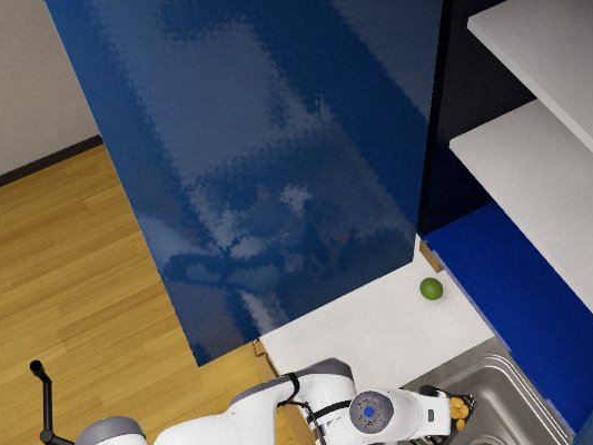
How far does the surface at (569, 150) lie from the point of view of this shot (meters)? Round it. Just the number.
Answer: 1.2
Depth reading at the surface at (21, 416) (meters)? Round it. Just the number.
Answer: 2.9
Is the surface at (492, 3) set back farther from the camera than the surface at (155, 433)? Return a boolean.
Answer: false
Quick one: depth of the surface at (494, 371) (meters)? Round it. Just the number.
Answer: 2.0
When you look at this photo, can you tell me which of the two, the surface at (427, 401) or the surface at (573, 193), is positioned farther away from the camera that took it?
Answer: surface at (427, 401)
Say how far the surface at (492, 3) is from the surface at (21, 416). I need it in meters. Round it. Just the number.
Answer: 2.5
How far is the surface at (155, 433) away from the surface at (569, 150) (meters)? Round it. Just the number.
Answer: 2.1
